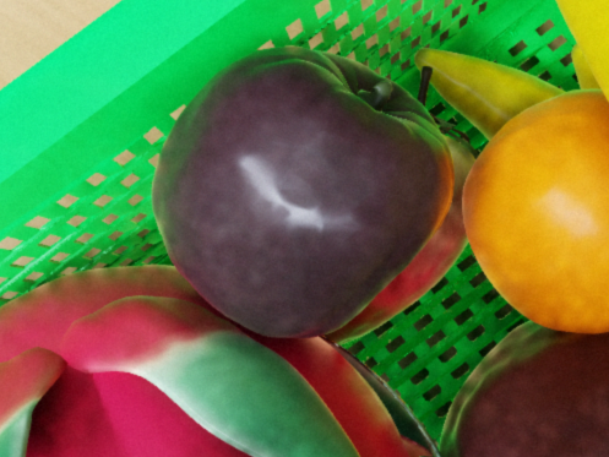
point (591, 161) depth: 126 millimeters
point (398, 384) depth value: 207 millimeters
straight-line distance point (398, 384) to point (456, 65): 104 millimeters
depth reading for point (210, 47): 121 millimeters
